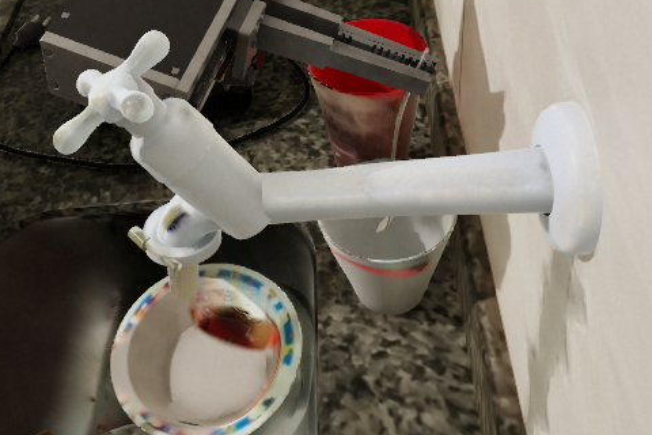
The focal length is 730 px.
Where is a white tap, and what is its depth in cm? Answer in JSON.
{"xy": [238, 197], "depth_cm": 27.9}
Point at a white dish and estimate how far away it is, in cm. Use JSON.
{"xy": [234, 354], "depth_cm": 66.5}
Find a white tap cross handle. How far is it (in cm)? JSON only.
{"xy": [109, 89], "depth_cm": 24.8}
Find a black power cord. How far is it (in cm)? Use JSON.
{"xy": [37, 30], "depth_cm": 86.0}
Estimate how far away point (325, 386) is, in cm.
50.4
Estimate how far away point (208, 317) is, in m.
0.689
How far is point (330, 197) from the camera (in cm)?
28.0
